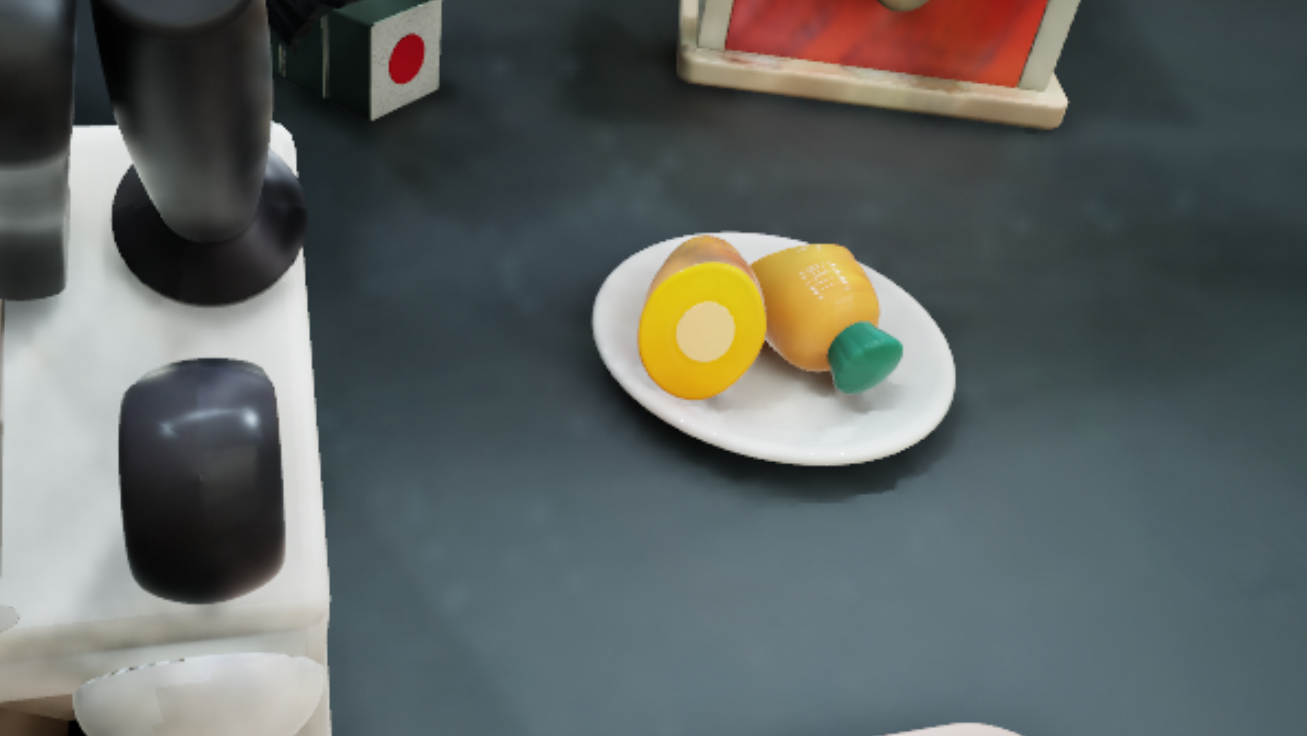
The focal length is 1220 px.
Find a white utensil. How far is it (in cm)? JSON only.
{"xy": [128, 723], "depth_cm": 13.4}
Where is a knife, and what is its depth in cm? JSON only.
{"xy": [14, 31], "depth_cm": 9.6}
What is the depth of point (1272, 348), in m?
0.374
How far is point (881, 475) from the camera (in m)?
0.315
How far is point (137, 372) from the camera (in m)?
0.144
